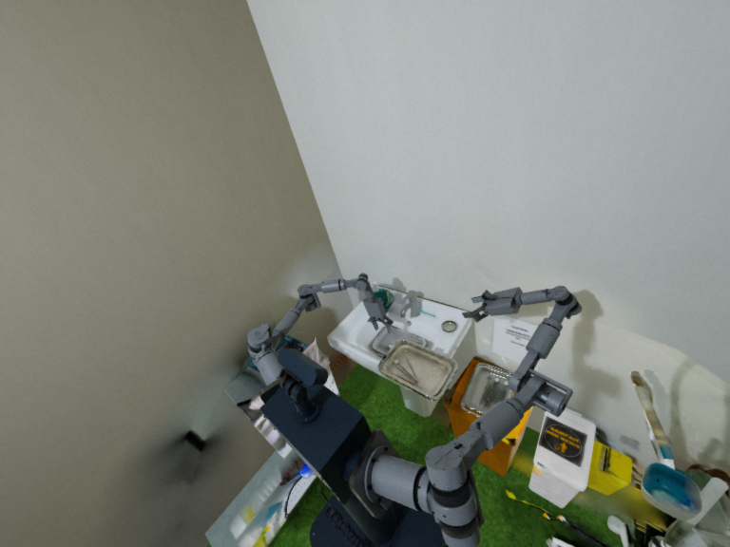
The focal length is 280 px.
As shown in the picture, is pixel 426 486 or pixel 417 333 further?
pixel 417 333

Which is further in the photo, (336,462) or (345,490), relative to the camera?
(345,490)

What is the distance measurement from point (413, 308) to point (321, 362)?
56.5cm

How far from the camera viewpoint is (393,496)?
2.015 ft

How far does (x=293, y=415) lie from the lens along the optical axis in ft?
2.52

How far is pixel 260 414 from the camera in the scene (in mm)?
1271

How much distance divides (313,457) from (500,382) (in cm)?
112.3

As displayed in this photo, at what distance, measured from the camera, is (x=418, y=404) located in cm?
178.4

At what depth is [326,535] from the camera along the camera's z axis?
130.9 centimetres

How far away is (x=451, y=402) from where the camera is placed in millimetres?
1420

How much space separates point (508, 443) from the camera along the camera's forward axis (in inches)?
49.81

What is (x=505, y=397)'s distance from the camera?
4.486 ft

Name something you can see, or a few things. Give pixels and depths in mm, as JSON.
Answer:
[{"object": "metal tray", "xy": [428, 369], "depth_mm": 1194}, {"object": "orange box", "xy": [451, 400], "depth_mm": 1428}, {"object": "white waste bin", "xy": [573, 446], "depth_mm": 1249}]

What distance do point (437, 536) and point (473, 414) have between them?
0.52m

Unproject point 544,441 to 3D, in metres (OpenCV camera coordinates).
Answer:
(0.819, 0.767, 1.286)

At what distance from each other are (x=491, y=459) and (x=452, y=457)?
1.22 meters

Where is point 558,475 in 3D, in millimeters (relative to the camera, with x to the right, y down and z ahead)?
(817, 854, 1189)

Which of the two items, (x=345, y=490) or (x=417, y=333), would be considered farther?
(x=417, y=333)
